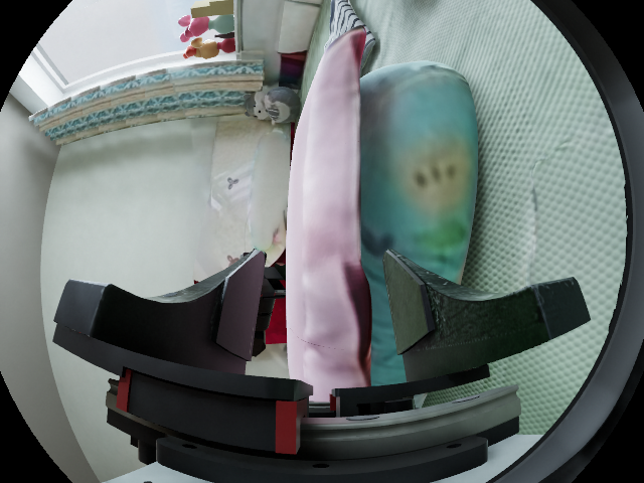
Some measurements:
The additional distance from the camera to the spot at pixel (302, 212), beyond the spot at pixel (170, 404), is 0.166 m.
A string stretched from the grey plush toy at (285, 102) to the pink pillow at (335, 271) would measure 1.299 m.
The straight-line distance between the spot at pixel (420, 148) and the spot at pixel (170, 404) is 0.206 m.
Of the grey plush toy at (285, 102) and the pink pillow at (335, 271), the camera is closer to the pink pillow.
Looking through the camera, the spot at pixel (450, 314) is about 0.068 m away.
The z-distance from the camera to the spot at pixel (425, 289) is 0.088 m.
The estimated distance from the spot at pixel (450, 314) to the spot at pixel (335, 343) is 0.107 m.
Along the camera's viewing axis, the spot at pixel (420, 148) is 0.173 m out.
